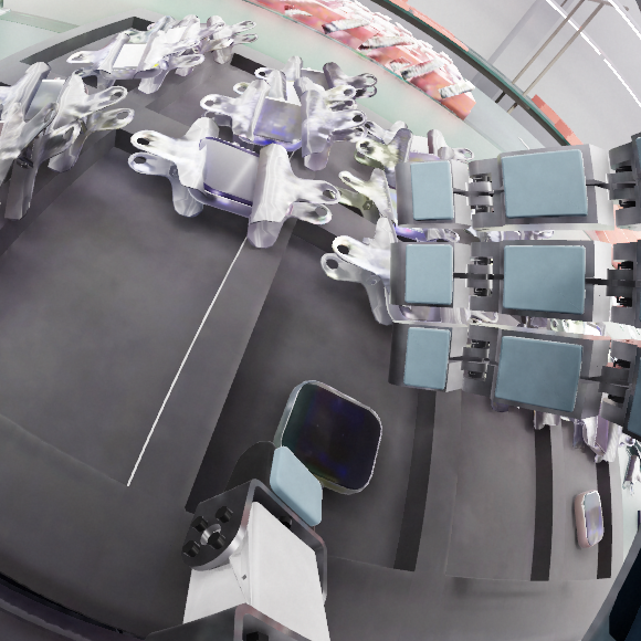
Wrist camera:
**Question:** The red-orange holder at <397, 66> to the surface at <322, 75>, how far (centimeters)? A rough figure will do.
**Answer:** Looks like 40 centimeters.

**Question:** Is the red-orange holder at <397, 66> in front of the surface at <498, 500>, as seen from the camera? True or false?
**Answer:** false

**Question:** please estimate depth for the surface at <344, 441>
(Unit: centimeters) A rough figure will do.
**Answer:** Its depth is about 14 centimeters.

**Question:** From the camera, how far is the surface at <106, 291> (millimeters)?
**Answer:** About 135 millimeters.

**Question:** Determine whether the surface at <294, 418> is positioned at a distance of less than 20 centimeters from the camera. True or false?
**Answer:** true

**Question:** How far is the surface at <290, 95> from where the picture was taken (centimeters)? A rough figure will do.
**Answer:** It's roughly 25 centimeters from the lens.

